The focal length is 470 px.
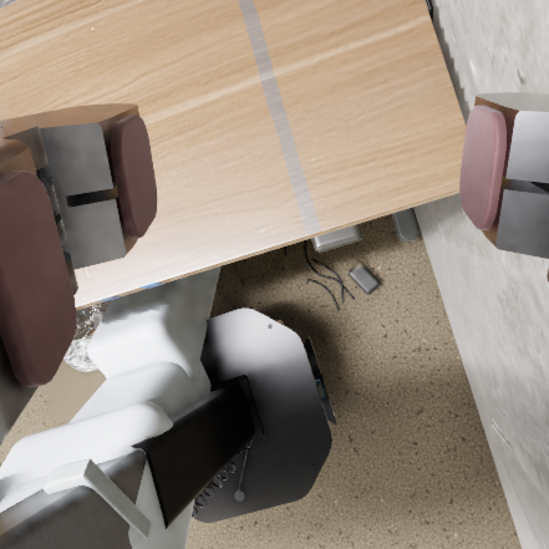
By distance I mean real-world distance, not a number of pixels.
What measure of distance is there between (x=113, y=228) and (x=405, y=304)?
141.1 centimetres

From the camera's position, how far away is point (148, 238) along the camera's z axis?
64.9 centimetres

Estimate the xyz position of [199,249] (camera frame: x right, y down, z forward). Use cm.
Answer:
(-9.7, -3.3, 63.1)

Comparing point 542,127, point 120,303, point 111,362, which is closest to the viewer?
point 542,127

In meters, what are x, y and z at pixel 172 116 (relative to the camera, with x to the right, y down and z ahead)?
(-0.137, -0.215, 0.648)

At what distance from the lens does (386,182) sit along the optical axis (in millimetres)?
578

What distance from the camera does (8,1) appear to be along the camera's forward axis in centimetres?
71.7

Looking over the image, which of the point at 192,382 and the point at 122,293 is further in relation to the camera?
the point at 192,382

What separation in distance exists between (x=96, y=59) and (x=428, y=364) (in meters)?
1.19

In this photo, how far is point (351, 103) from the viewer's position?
59.2 cm

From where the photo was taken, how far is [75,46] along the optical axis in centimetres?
68.8

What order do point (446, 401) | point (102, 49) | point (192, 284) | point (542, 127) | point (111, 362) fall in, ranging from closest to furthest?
point (542, 127) → point (102, 49) → point (111, 362) → point (192, 284) → point (446, 401)

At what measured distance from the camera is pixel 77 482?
64.0 cm

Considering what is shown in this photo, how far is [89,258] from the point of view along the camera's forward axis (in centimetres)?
11.7

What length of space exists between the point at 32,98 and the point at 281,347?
2.657 ft

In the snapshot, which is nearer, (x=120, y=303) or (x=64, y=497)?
(x=64, y=497)

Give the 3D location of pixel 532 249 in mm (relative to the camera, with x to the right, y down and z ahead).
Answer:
(61, -6, 110)

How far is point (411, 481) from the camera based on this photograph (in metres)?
1.43

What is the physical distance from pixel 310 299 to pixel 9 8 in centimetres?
106.4

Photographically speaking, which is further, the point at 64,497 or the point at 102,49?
the point at 102,49

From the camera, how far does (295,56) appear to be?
611 millimetres

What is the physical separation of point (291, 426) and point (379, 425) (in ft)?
1.15

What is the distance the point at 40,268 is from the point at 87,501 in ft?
2.17
